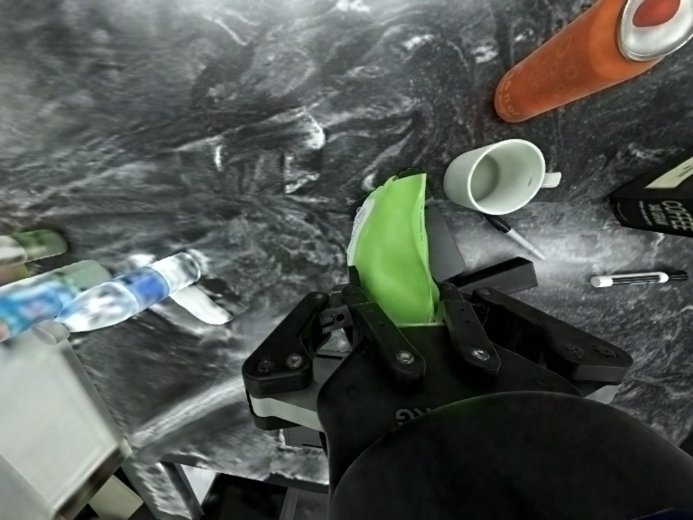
Of the small bottle at x=46, y=247 and the point at x=393, y=348, the one in front from the camera's view is the point at x=393, y=348.
Relative to the camera, the water bottle at x=100, y=298 sits at a depth of thirty centimetres.
The white mug at x=487, y=190 appears at a camera distance of thirty-three centimetres.
The distance from the camera to the point at x=503, y=318 is eleven centimetres.
